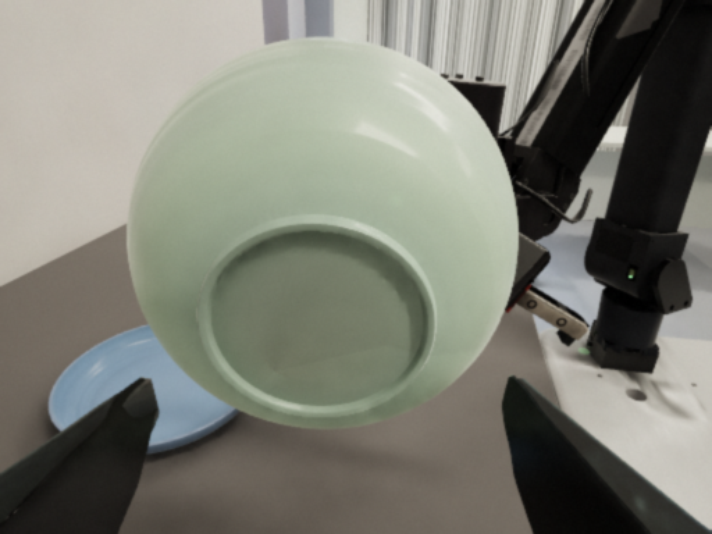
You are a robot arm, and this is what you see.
From the hand's current position, the spot at pixel column 540, row 188 is to the right.
For the fingers to point right at the green bowl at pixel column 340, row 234, the wrist-cam view says move up.
Among the spot at pixel column 683, row 98 and the spot at pixel column 383, row 241, the end effector's fingertips are closer to the spot at pixel column 383, row 241.
The approach-axis offset between the TCP and the green bowl is two centimetres.
The approach depth from the fingertips to the spot at pixel column 540, row 188 is about twenty-six centimetres.
